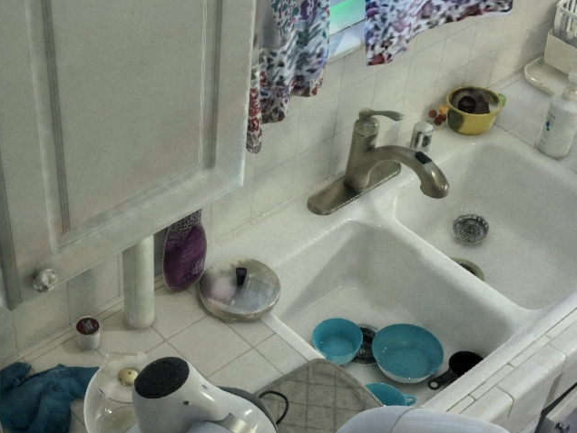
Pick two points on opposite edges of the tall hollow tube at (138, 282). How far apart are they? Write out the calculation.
Physical span: about 5.4 cm
Edge pixels: (123, 282), (154, 282)
Span in pixels = 154 - 123 = 31 px
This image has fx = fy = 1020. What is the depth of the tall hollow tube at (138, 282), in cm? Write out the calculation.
Distance from the camera = focal length * physical span / span in pixels = 1020 * 5.4 / 31 = 177.7 cm
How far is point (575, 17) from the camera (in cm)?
240.6
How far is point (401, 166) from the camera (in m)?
2.24
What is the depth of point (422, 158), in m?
1.93
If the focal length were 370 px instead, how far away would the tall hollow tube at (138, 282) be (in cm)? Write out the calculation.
Distance from the camera = focal length * physical span / span in pixels = 370 * 5.4 / 31 = 64.5 cm
